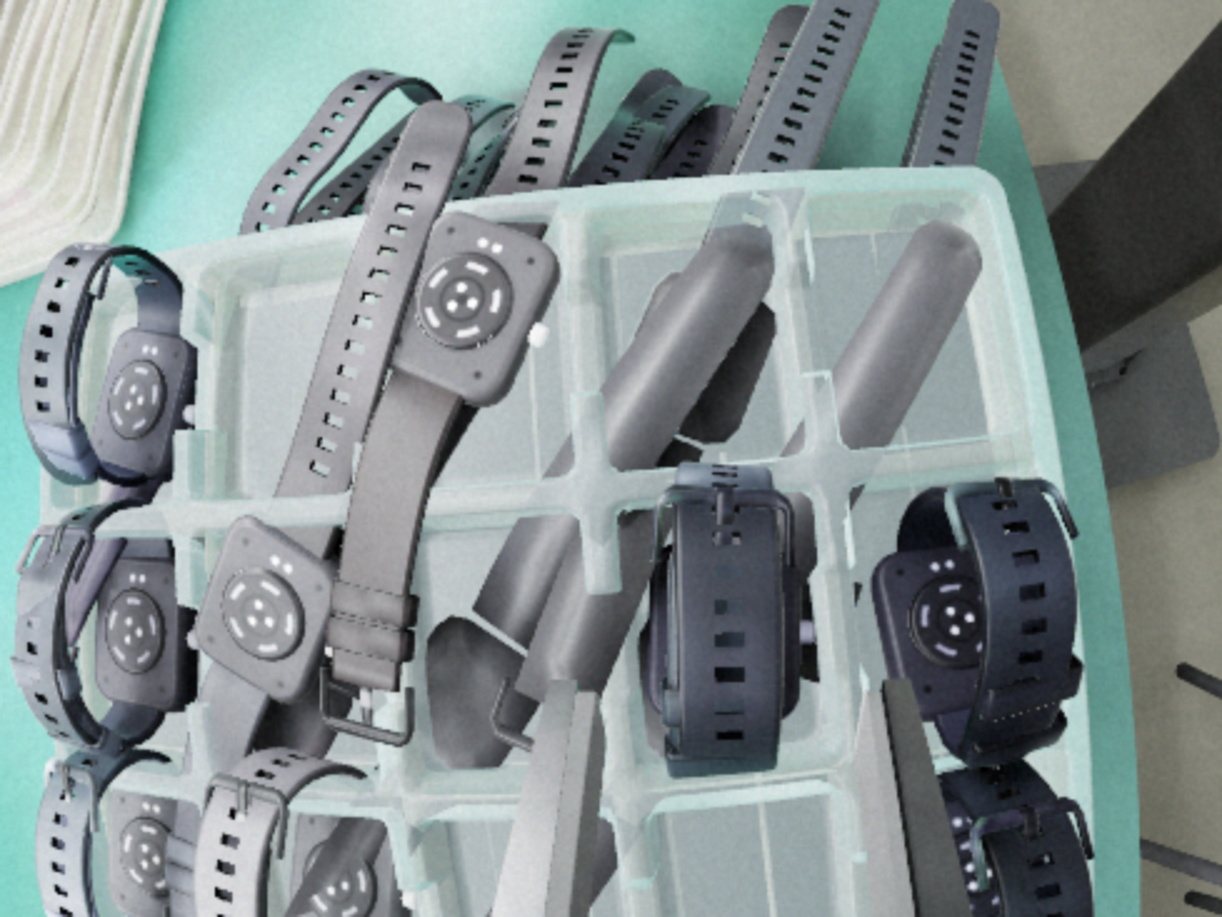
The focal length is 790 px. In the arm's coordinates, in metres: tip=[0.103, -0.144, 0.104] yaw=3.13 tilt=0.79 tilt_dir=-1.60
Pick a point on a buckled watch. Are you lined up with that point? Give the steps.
Buckled watch: at (743, 625)
Where the gripper would land, going straight down: (726, 689)
Offset right in the picture ≈ 0.003 m
Offset up in the picture ≈ 0.012 m
Picture right, in the arm's axes = (cos(yaw), sin(yaw)) = (cos(3.13), sin(3.13)) = (-1.000, 0.012)
Picture up, in the arm's axes = (-sin(yaw), cos(yaw)) = (-0.012, -1.000)
Move = offset right · picture right + offset up · picture up = 0.003 · (-1.000, 0.012) + 0.012 · (-0.012, -1.000) = (-0.003, -0.012) m
Target = tip + move = (0.103, -0.144) + (-0.003, -0.012) = (0.100, -0.156) m
Distance to move = √((-0.003)² + (-0.012)²) = 0.012 m
Lined up (within 0.02 m)? 0.012 < 0.02, so yes
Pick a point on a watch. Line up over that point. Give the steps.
Watch: at (441, 143)
Where the gripper would land, going straight down: (726, 689)
Offset right in the picture ≈ -0.076 m
Offset up in the picture ≈ 0.131 m
Picture right, in the arm's axes = (cos(yaw), sin(yaw)) = (cos(3.13), sin(3.13)) = (-1.000, 0.012)
Picture up, in the arm's axes = (-sin(yaw), cos(yaw)) = (-0.012, -1.000)
Move = offset right · picture right + offset up · picture up = -0.076 · (-1.000, 0.012) + 0.131 · (-0.012, -1.000) = (0.074, -0.132) m
Target = tip + move = (0.103, -0.144) + (0.074, -0.132) = (0.177, -0.276) m
Distance to move = √(0.074² + (-0.132)²) = 0.151 m
Lined up before moving (within 0.02 m)? 0.151 ≥ 0.02, so no
